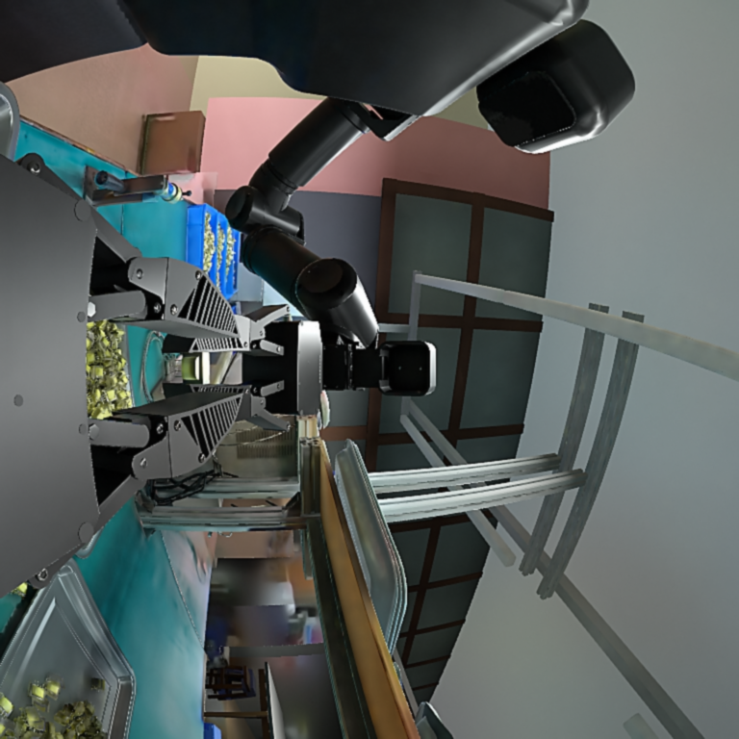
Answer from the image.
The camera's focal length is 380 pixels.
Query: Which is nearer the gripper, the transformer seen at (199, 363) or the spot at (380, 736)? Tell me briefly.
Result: The transformer seen at (199, 363) — that one's closer.
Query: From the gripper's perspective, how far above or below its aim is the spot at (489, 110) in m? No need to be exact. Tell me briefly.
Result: Estimate: 0.27 meters up.
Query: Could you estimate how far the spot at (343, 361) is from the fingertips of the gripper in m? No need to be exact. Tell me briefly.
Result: Around 0.18 meters to the spot at (343, 361).
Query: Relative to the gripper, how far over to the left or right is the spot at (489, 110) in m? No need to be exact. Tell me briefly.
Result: Looks like 0.18 meters right.
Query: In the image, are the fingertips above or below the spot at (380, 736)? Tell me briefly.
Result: In the image, the fingertips are above the spot at (380, 736).
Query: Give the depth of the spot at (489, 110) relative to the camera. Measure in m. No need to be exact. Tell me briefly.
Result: It's 0.33 meters away.
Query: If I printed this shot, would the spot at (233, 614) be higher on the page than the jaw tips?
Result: No.
